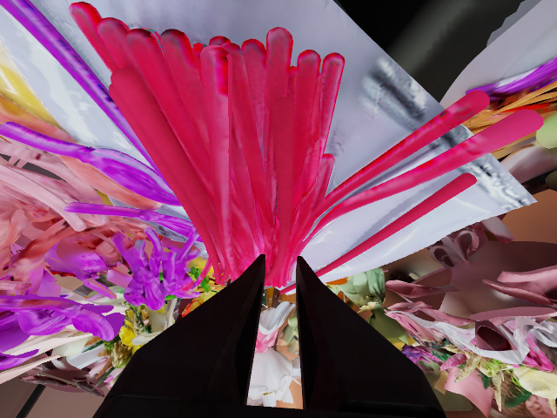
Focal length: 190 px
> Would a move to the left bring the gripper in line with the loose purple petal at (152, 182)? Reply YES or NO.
YES.
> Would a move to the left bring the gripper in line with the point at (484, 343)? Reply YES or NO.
NO.
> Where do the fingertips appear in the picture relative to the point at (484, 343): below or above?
The fingertips appear above the point at (484, 343) in the picture.
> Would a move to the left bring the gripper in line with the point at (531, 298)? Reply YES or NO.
NO.
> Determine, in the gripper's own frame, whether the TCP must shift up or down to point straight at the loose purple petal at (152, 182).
To aim directly at the loose purple petal at (152, 182), the end effector must shift, in its own frame, up.
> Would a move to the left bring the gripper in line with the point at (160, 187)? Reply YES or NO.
YES.
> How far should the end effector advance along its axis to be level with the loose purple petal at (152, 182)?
Depth-wise, along the approach, the loose purple petal at (152, 182) lies in front of the fingers by 4.2 centimetres.
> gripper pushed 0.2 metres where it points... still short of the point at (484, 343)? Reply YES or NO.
NO.
